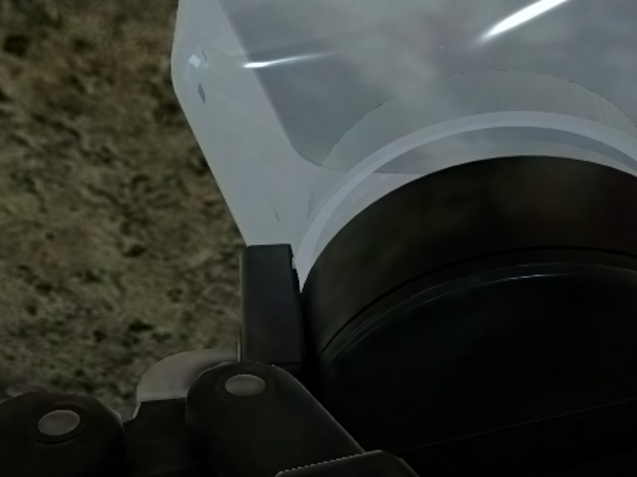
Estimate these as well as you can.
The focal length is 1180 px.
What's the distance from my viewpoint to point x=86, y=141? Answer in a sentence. Point x=86, y=141 appears at a camera distance of 35.2 centimeters.
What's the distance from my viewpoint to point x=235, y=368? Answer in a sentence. Point x=235, y=368 appears at a camera distance of 12.3 centimeters.
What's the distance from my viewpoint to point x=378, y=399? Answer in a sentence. Point x=378, y=399 appears at a camera distance of 13.1 centimeters.
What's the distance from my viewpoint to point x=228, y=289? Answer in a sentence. Point x=228, y=289 appears at a camera distance of 39.2 centimeters.
